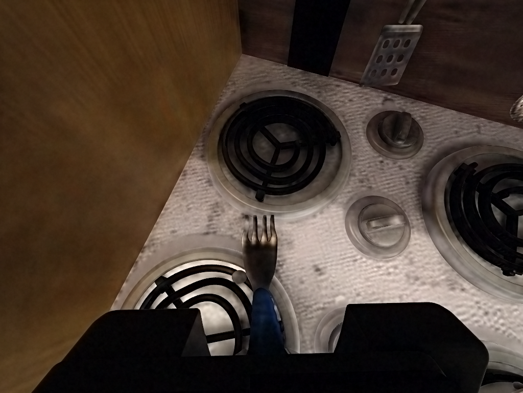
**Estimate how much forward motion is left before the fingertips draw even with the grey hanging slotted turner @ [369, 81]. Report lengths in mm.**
In the pointing direction, the distance still to close between the jaws and the grey hanging slotted turner @ [369, 81] is 99 millimetres.

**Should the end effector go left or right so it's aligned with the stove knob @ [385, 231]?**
In this image, the stove knob @ [385, 231] sits on the gripper's right.

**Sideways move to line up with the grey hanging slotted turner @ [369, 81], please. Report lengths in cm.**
The TCP must translate sideways to align with the grey hanging slotted turner @ [369, 81], by 8.3 centimetres right.

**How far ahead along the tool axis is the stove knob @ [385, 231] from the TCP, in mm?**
The remaining forward travel before the fingers are even with the stove knob @ [385, 231] is 69 millimetres.

